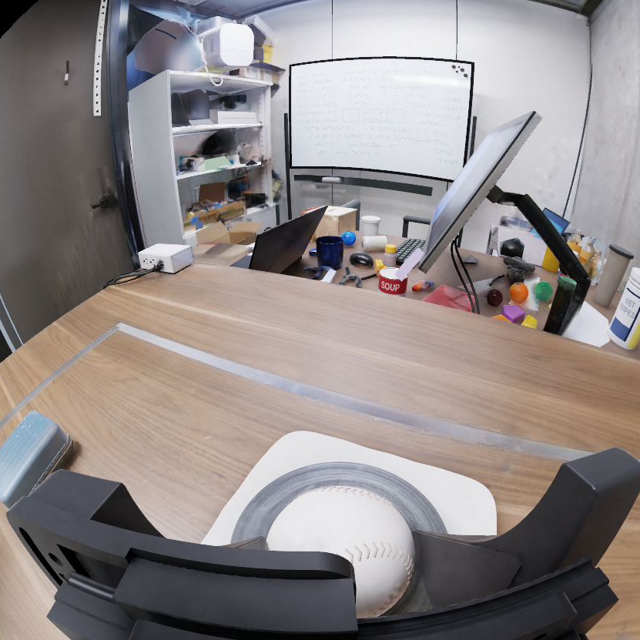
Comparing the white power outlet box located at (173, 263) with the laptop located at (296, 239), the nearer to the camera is the white power outlet box.
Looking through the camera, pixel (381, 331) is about 17.7 in away.
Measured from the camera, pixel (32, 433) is 9.0 in away.
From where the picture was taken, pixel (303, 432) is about 10.7 in away.
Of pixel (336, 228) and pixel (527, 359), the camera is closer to pixel (527, 359).
